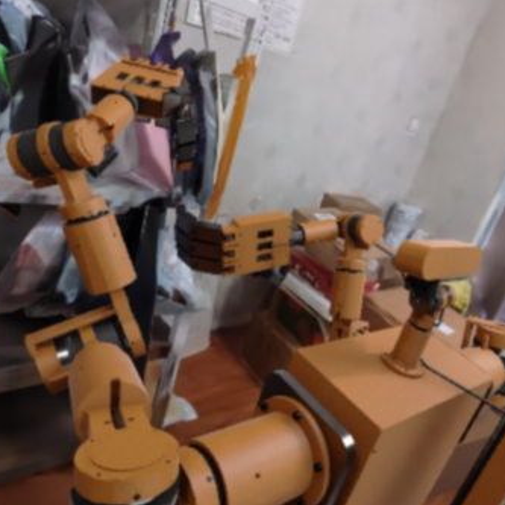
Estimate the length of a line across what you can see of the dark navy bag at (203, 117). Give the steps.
Actual span ≈ 36.3 cm
Opposite edges: (202, 65), (206, 203)
Span in the image = √((206 - 202)² + (203 - 65)²) = 138 px
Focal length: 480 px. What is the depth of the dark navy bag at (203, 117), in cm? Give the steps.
Distance = focal length · actual span / span in the image = 480 · 36.3 / 138 = 126.3 cm
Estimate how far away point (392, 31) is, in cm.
235.8
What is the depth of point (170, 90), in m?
0.806
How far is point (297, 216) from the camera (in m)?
2.206
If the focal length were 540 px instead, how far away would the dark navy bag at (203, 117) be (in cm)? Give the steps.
Distance = focal length · actual span / span in the image = 540 · 36.3 / 138 = 142.0 cm
